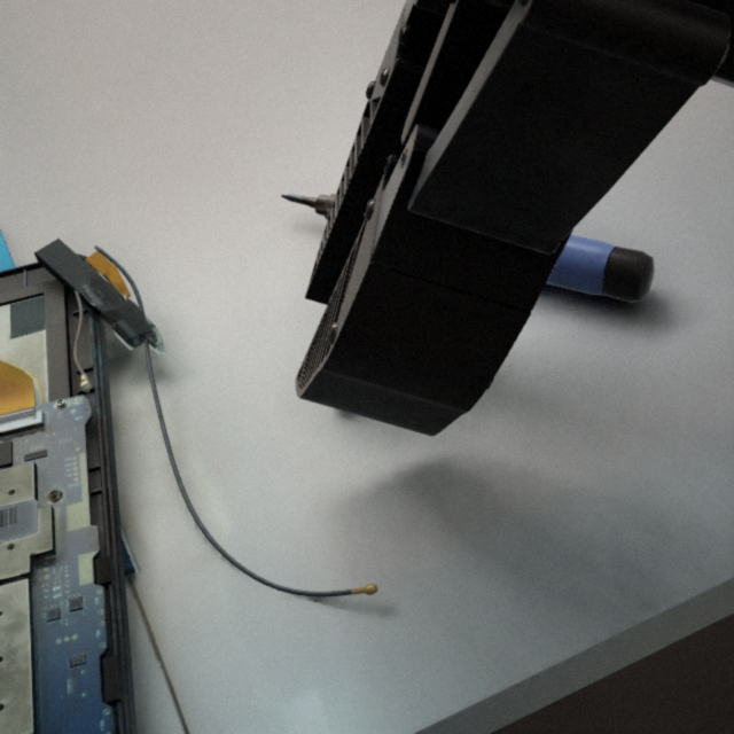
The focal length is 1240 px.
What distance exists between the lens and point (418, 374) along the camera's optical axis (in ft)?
0.685

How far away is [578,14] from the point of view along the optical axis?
0.137m

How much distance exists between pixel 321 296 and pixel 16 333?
75mm

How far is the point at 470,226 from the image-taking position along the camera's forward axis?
0.183 meters

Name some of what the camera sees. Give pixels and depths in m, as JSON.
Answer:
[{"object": "blue handled precision screwdriver", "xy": [580, 272], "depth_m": 0.274}]

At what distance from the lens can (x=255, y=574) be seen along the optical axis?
245mm

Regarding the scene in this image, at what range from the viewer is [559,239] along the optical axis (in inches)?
7.20

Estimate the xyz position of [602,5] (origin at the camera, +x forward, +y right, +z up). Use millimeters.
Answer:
(137, 26, 40)

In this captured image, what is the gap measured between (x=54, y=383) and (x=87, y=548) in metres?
0.048

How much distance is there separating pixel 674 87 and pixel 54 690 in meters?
0.150

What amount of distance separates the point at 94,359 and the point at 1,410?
0.023 metres

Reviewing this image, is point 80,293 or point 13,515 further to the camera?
point 80,293

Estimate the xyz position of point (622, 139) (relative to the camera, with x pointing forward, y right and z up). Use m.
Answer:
(0.156, 0.032, 0.029)

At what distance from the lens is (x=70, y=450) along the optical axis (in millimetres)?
259

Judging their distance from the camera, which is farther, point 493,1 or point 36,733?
point 36,733

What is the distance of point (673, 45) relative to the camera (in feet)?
0.456

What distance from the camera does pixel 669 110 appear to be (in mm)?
149

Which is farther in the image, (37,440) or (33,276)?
(33,276)
